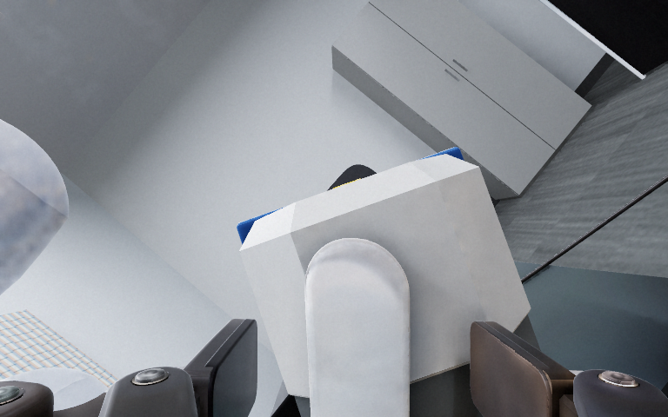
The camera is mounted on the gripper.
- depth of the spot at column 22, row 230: 21cm.
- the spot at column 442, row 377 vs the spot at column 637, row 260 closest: The spot at column 442, row 377.
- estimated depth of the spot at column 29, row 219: 21cm.
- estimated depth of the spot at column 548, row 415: 7cm.
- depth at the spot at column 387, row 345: 11cm.
